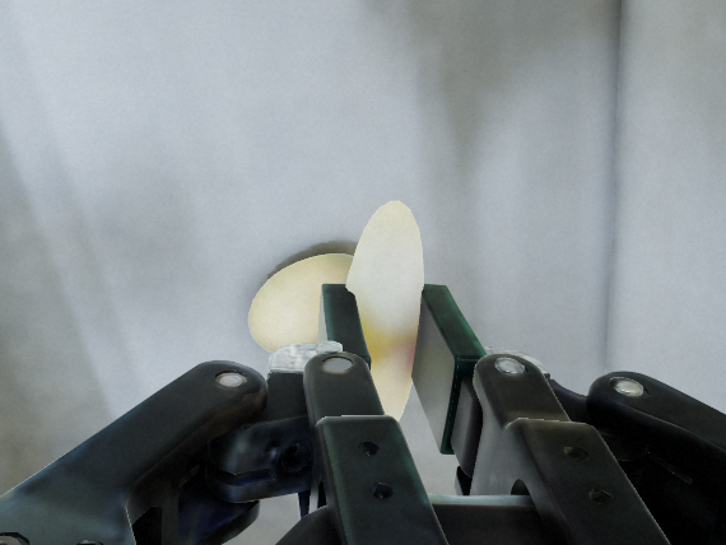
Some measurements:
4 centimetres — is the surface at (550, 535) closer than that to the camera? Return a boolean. false
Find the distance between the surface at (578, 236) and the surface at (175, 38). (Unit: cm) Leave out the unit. 17.4
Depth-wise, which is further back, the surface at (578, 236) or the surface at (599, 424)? surface at (578, 236)
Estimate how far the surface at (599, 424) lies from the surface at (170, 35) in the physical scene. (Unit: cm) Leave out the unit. 18.3
